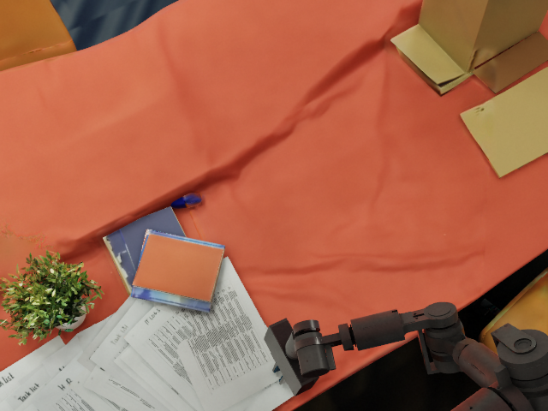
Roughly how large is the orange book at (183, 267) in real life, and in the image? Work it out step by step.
True size: about 19.1 cm
Edge pixels: (141, 259), (216, 275)
Apparent size = sqrt((216 - 141)^2 + (275 - 259)^2) = 77 px
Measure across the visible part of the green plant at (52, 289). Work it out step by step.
True size: about 21.6 cm
Edge pixels: (2, 328), (81, 269)
Apparent size = sqrt((81 - 2)^2 + (328 - 269)^2) = 99 px
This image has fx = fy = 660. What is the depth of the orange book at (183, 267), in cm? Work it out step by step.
Distance from the camera = focal length * true size / apparent size = 660 * 19.1 / 77 = 163.7 cm
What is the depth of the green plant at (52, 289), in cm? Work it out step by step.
Distance from the camera = focal length * true size / apparent size = 660 * 21.6 / 99 = 144.0 cm
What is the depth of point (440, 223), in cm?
172.8
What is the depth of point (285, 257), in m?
1.687
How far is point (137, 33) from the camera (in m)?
1.999
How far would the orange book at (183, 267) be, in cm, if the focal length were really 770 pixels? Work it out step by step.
Distance from the camera = focal length * true size / apparent size = 770 * 19.1 / 77 = 191.0 cm
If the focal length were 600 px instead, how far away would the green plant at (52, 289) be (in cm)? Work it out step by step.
Distance from the camera = focal length * true size / apparent size = 600 * 21.6 / 99 = 130.9 cm
